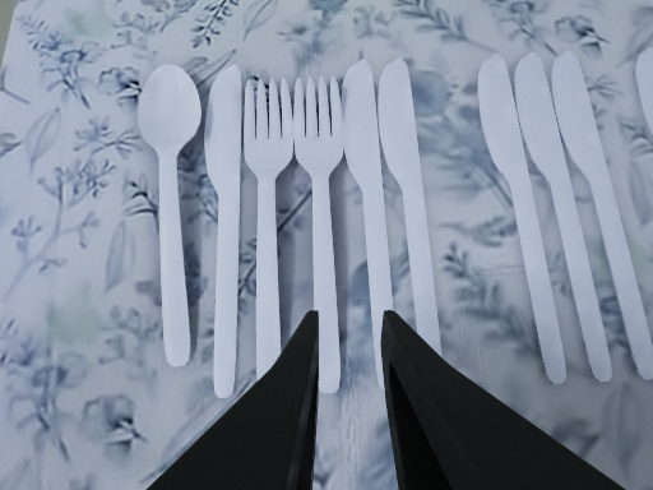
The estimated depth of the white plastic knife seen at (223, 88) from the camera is 20 cm.
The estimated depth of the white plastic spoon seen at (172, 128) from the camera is 19 cm.
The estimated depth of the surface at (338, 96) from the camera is 19 cm.
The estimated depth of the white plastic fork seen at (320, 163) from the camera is 18 cm.
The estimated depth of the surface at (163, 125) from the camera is 19 cm.
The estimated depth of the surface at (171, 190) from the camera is 18 cm.
